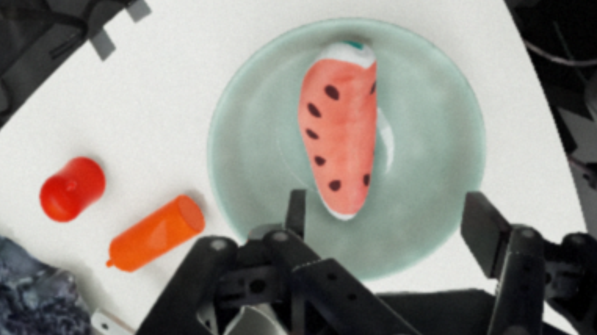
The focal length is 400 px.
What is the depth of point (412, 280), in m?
0.357
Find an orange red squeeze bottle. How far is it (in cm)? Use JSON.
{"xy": [173, 226], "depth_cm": 29.5}
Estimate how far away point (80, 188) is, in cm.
27.7
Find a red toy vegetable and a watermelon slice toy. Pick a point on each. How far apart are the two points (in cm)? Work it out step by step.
Red toy vegetable: pixel (66, 198), depth ≈ 26.2 cm
Watermelon slice toy: pixel (331, 144), depth ≈ 25.5 cm
Difference in the image plane ≈ 20.9 cm
Depth difference = 26.2 − 25.5 = 0.7 cm
Distance = √(difference in the image plane² + depth difference²) = √(20.9² + 0.7²) = 20.9 cm
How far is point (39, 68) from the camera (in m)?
1.017
